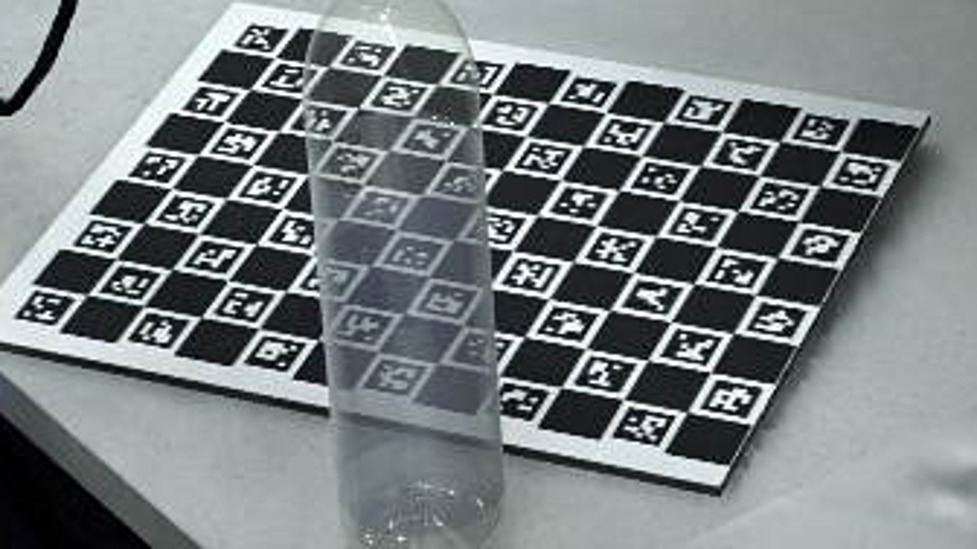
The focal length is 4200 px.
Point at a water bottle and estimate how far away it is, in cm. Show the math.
Position in the image: (414, 329)
Endpoints: (317, 268), (491, 255)
Apparent size = sqrt((491 - 317)**2 + (268 - 255)**2) = 174 px
Physical size ~ 7.2 cm
Distance = focal length * physical size / apparent size = 4200 * 7.2 / 174 = 173.8 cm
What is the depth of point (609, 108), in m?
2.065
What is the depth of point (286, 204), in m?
2.027
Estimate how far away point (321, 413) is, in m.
1.893
